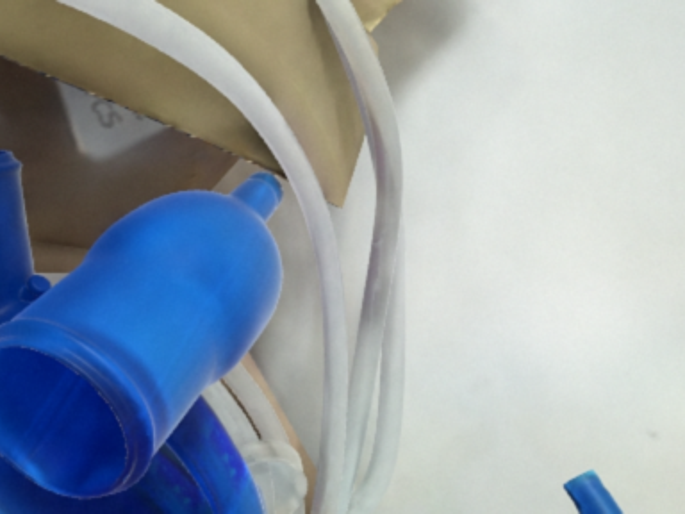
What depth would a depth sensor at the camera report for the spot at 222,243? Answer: 20.6 cm.
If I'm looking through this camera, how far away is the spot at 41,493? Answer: 22.4 cm.
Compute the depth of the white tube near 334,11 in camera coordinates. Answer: 38.2 cm.
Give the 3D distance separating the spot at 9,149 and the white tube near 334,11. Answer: 21.4 cm.
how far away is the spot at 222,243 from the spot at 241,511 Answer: 11.6 cm.
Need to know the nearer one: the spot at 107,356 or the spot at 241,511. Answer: The spot at 107,356.
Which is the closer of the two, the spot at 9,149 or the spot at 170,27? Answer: The spot at 170,27.
